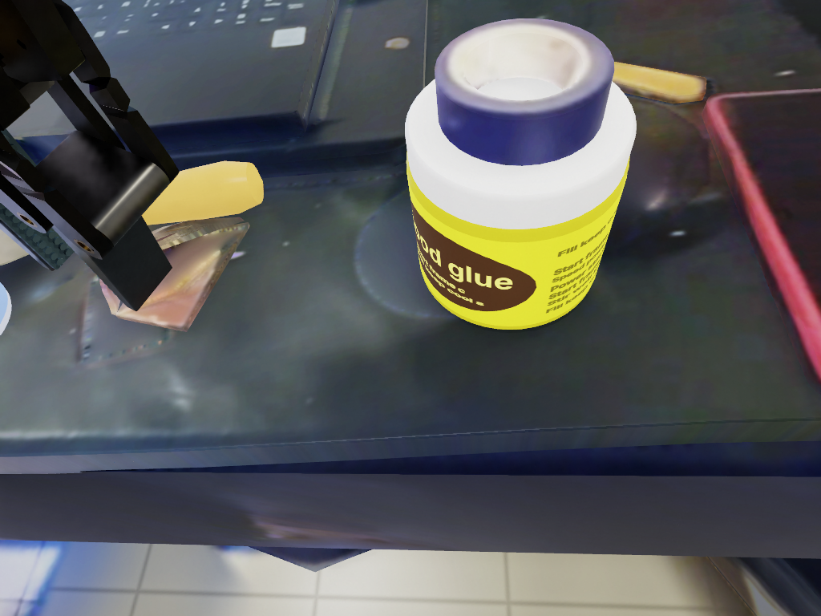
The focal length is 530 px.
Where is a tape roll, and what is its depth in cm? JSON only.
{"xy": [541, 40], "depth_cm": 17.3}
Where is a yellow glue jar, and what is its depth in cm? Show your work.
Position in the image: (537, 269)
Endpoints: (416, 239), (605, 244)
Size in the image = √((605 − 416)² + (244 − 239)²) = 189 px
True size ≈ 6.9 cm
Distance = focal length × true size ÷ size in the image = 530 × 6.9 ÷ 189 = 19.3 cm
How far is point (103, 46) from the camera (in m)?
0.33
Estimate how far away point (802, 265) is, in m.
0.21
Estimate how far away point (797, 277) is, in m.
0.21
